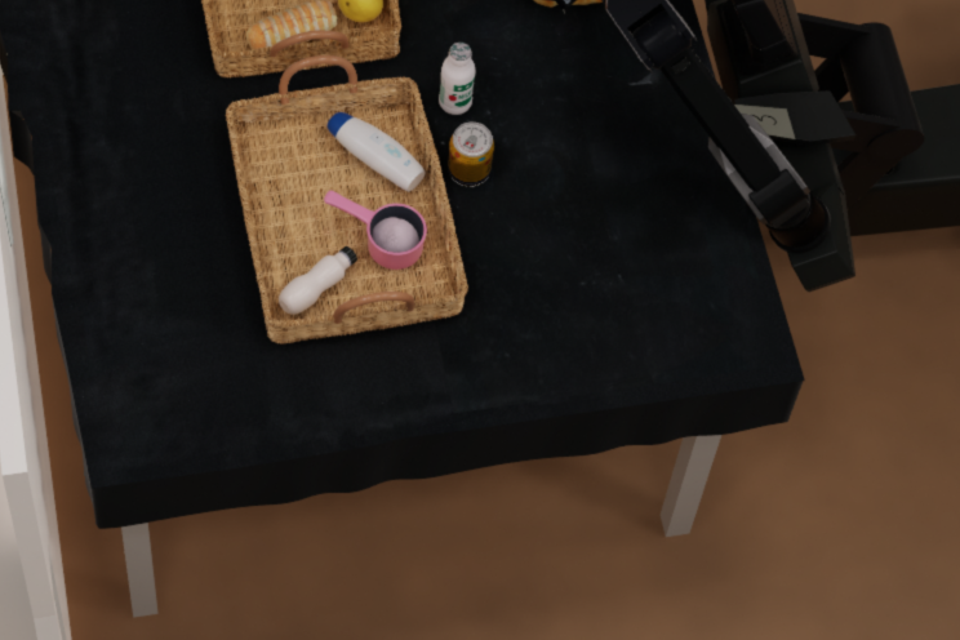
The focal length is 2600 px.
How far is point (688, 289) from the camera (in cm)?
369.8
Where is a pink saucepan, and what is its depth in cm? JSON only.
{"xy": [363, 212], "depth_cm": 368.9}
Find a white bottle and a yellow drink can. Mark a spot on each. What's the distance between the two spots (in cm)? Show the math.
White bottle: pixel (349, 129), depth ≈ 377.9 cm
Yellow drink can: pixel (466, 140), depth ≈ 372.8 cm
Gap in the image plane ≈ 16.8 cm
Depth gap = 377.9 − 372.8 = 5.1 cm
Distance = √(gap in the image plane² + depth gap²) = √(16.8² + 5.1²) = 17.6 cm
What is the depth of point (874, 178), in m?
4.239
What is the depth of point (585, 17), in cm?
394.6
